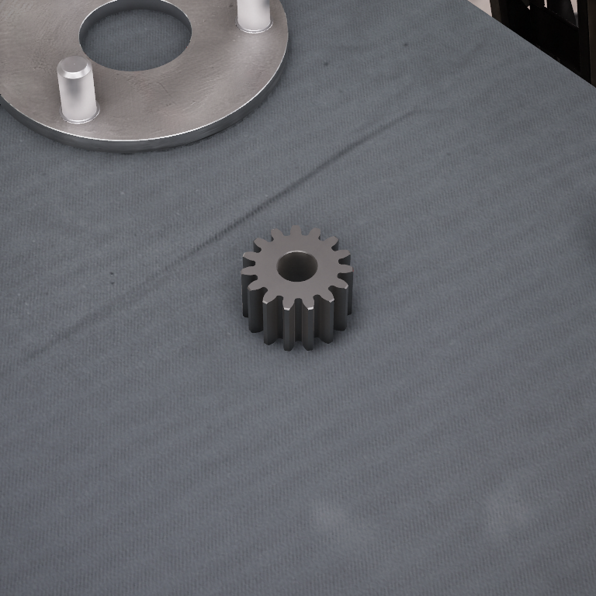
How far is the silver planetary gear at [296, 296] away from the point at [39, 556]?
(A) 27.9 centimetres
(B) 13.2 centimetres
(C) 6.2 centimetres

(B)

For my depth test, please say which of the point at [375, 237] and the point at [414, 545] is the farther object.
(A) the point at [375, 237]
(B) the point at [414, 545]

(A)

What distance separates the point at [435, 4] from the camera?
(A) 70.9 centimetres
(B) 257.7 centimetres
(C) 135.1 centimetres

(A)

